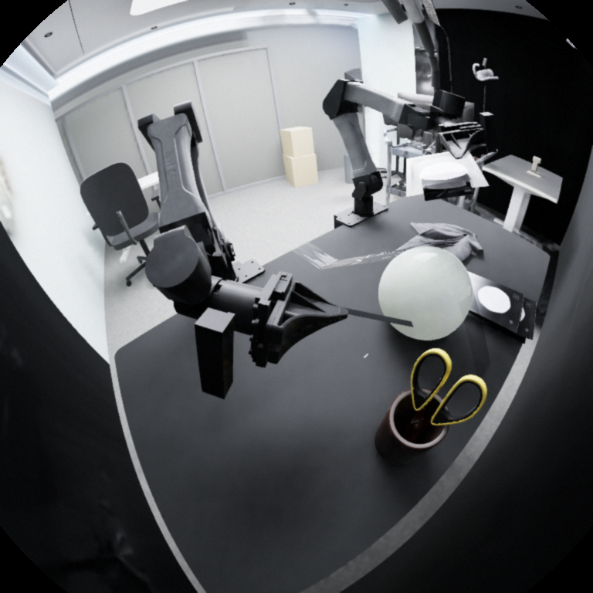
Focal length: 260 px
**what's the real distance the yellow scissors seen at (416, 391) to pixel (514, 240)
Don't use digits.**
seven hundred sixty-eight millimetres

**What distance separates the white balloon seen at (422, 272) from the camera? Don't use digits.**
three hundred fifty-three millimetres

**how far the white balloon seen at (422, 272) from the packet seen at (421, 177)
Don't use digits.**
one hundred sixty-two millimetres

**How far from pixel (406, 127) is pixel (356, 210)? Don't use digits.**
one thousand three hundred ninety-one millimetres

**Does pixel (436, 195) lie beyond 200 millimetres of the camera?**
yes

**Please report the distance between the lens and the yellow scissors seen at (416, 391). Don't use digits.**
two hundred fifty-nine millimetres

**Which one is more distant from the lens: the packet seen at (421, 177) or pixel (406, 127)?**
pixel (406, 127)

